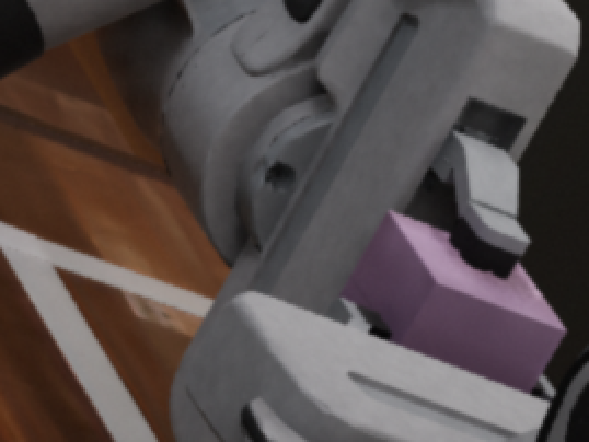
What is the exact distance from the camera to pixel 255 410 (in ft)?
5.233

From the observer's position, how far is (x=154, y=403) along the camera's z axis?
2135mm

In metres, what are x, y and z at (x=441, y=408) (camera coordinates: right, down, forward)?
(0.043, 0.055, 1.639)

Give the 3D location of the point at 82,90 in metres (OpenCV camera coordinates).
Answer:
(-0.094, -0.058, 2.444)

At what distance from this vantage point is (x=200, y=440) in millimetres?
1813

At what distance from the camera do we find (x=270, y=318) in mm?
1629

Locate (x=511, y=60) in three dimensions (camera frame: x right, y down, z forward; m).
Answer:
(0.068, -0.051, 1.747)

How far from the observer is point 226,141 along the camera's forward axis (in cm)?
181.7

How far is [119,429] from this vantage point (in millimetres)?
2090

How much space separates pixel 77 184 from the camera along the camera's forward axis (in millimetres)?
2325

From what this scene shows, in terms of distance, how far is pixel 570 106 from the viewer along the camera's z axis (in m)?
3.638

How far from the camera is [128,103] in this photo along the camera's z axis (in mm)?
1906
